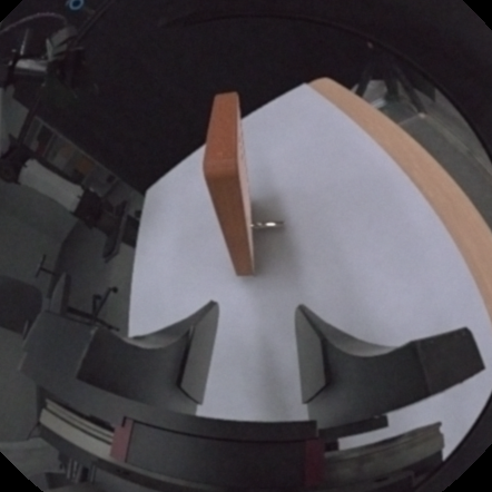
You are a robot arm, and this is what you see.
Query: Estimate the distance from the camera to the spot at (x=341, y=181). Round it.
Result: Around 26 cm
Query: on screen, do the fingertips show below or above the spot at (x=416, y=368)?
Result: Above
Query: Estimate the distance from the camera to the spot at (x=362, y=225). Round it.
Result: Around 22 cm
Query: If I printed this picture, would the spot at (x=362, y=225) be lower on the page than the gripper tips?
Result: No
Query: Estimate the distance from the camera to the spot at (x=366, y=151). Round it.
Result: Around 25 cm
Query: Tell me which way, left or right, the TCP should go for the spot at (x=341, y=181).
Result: Right
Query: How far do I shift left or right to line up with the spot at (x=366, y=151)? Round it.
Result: Right 14 cm
